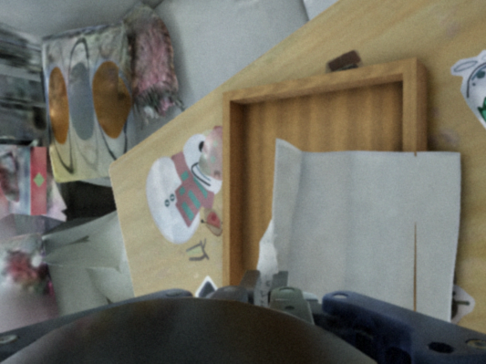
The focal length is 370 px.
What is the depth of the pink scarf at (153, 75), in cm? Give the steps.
Actual span ≈ 37.8 cm
Opposite edges: (136, 3), (163, 117)
Span in the image = sqrt((163 - 136)^2 + (117 - 3)^2) = 117 px
Distance from the camera = focal length * actual span / span in the image = 370 * 37.8 / 117 = 119.5 cm
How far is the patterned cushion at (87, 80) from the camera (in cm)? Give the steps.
Actual span ≈ 48.9 cm
Opposite edges: (83, 27), (95, 177)
Span in the image = sqrt((95 - 83)^2 + (177 - 27)^2) = 150 px
Distance from the camera = focal length * actual span / span in the image = 370 * 48.9 / 150 = 120.6 cm
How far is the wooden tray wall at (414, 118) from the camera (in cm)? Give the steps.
Actual span ≈ 5.9 cm
Opposite edges: (414, 57), (414, 155)
Span in the image = 155 - 57 = 98 px
Distance from the camera = focal length * actual span / span in the image = 370 * 5.9 / 98 = 22.3 cm
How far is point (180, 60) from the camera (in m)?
1.211
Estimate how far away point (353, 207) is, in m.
0.220
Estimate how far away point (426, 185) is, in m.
0.225
